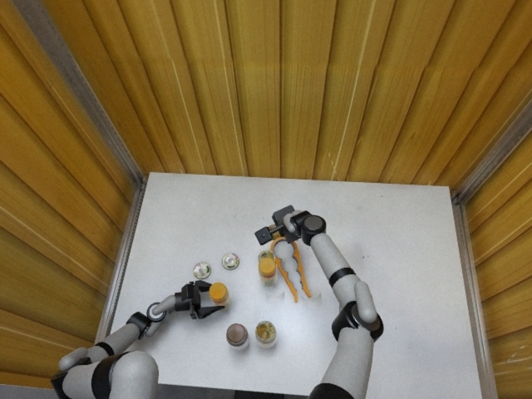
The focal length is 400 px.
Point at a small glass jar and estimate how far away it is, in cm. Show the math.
Position in the image: (268, 335)
Opposite edges: (266, 320), (266, 348)
Span in the image = 348 − 320 = 28 px
Real span ≈ 8.1 cm
Distance = focal length × real span ÷ span in the image = 400 × 8.1 ÷ 28 = 115.7 cm
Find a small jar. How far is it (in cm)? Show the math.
Position in the image: (233, 337)
Opposite edges: (227, 341), (247, 331)
Span in the image = √((247 − 227)² + (341 − 331)²) = 22 px
Real span ≈ 6.2 cm
Distance = focal length × real span ÷ span in the image = 400 × 6.2 ÷ 22 = 112.7 cm
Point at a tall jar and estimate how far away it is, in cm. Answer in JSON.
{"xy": [220, 299], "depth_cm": 115.3}
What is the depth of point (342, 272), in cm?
89.8
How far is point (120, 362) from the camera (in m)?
0.711
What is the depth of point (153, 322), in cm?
116.5
